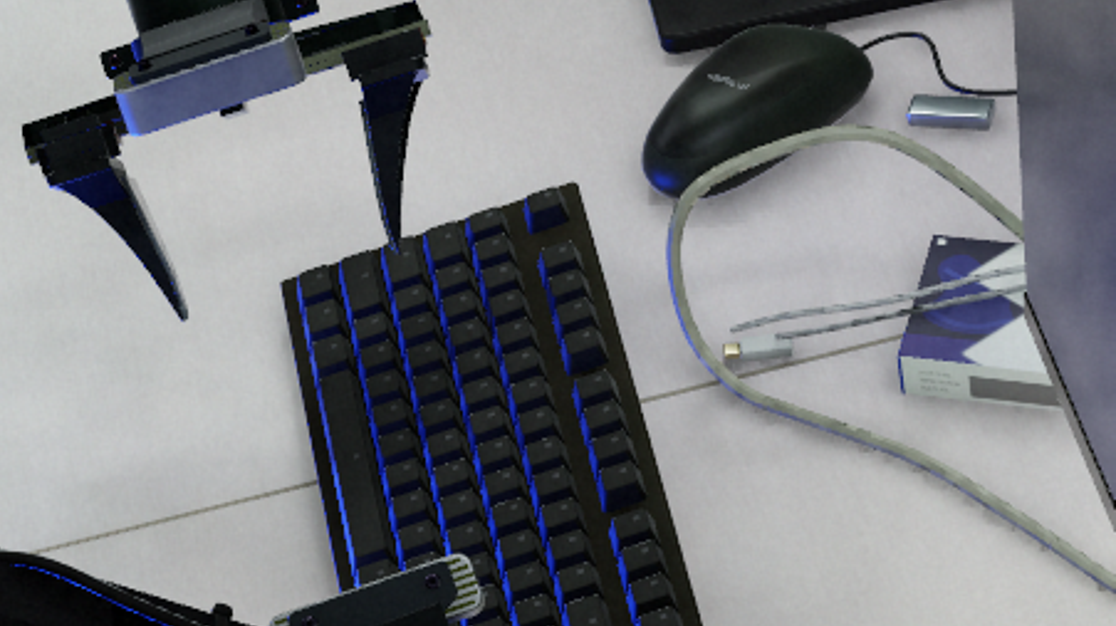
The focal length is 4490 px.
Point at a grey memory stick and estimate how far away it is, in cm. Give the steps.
Pixel: (978, 120)
Edges: (908, 110), (994, 114)
Apparent span = √((994 - 908)² + (114 - 110)²) = 86 px
True span ≈ 3.7 cm
Distance from the camera = focal length · true span / apparent span = 4490 · 3.7 / 86 = 193.2 cm
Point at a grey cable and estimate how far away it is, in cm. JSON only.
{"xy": [951, 476], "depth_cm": 177.0}
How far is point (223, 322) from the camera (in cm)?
193.1
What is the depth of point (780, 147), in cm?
179.9
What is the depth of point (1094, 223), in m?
1.418
